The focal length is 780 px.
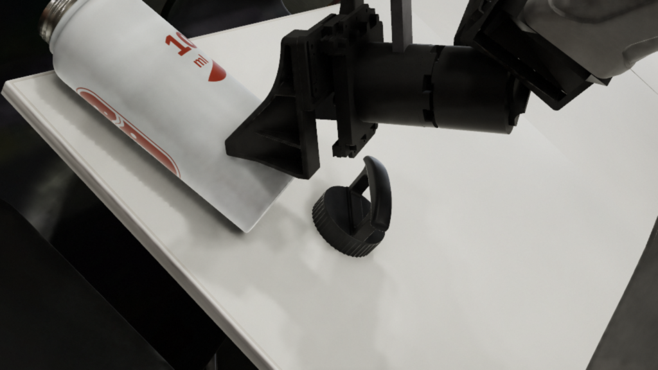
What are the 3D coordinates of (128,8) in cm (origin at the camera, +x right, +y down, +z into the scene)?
(-15.4, -13.6, 60.0)

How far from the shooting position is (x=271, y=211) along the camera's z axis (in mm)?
684

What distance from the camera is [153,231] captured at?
586 millimetres

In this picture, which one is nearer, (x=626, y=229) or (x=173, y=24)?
(x=626, y=229)

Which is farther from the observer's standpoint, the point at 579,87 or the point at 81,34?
the point at 81,34

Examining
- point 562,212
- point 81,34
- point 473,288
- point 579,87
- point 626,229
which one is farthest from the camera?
point 626,229

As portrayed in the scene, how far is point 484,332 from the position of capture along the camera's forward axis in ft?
2.456

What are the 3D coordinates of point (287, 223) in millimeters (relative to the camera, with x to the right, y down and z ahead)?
(-36, 34, 687)

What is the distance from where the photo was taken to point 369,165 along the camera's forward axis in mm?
712

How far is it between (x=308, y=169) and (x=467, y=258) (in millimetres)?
339

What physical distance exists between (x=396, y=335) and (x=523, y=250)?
29.6 cm

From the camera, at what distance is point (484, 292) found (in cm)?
79.6

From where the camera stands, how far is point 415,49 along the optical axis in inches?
20.74

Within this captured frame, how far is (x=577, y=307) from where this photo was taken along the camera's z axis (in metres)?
0.890

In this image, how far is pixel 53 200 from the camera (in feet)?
2.969

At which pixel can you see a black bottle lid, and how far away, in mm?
(362, 234), 688 mm

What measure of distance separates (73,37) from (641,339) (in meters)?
0.496

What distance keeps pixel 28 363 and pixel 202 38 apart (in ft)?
1.680
